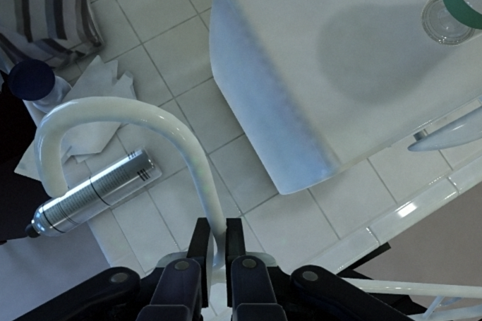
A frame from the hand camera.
**Question:** Give your best guess for how wide the silver spray can at column 75, row 202 is. Roughly is fine. Spell it out.
**Answer:** two inches

**Question:** For the white coat hanger at column 57, row 185 and the dark-topped whitish cylinder at column 42, row 88, whose distance to the camera is larger?
**Answer:** the dark-topped whitish cylinder

**Question:** I'd like the distance from the camera to the silver spray can at column 75, row 202. Roughly is fine. Spell it out.
**Answer:** fifteen inches

**Question:** If you stretched a string from the white coat hanger at column 57, row 185 straight to the silver spray can at column 75, row 202, how long would it be? Roughly is fine. Spell it out.
**Answer:** thirteen inches

**Question:** What is the longest measurement of the silver spray can at column 75, row 202? Roughly is fine. Spell it out.
**Answer:** eight inches

